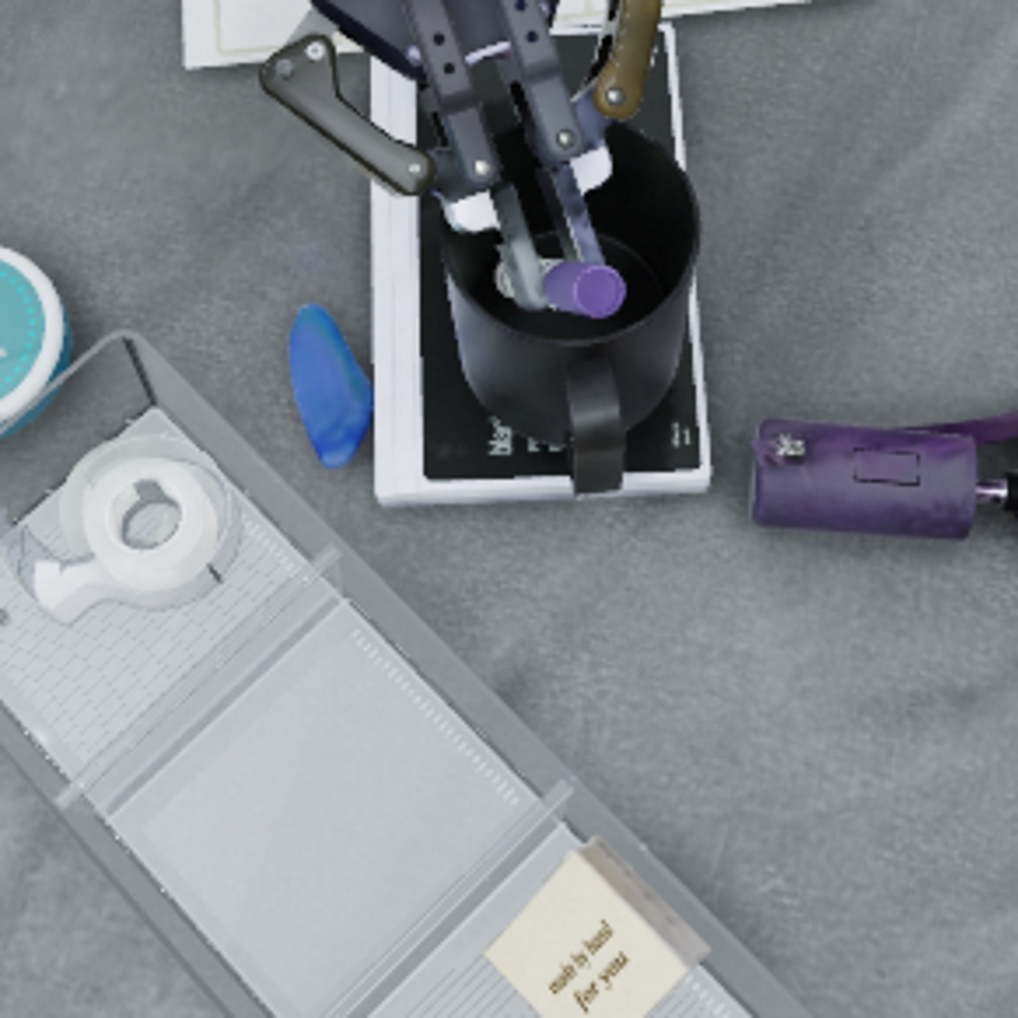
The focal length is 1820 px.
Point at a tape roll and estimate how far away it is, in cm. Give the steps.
Pixel: (218, 512)
Endpoints: (24, 593), (226, 483)
Span in pixels = √((226 − 24)² + (593 − 483)²) = 230 px
Physical span ≈ 8.1 cm
Depth = focal length × physical span / span in pixels = 1820 × 8.1 / 230 = 64.1 cm
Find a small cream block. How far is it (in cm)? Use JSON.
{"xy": [596, 914], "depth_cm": 57.1}
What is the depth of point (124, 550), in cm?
62.5
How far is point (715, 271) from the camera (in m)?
0.698
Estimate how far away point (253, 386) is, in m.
0.694
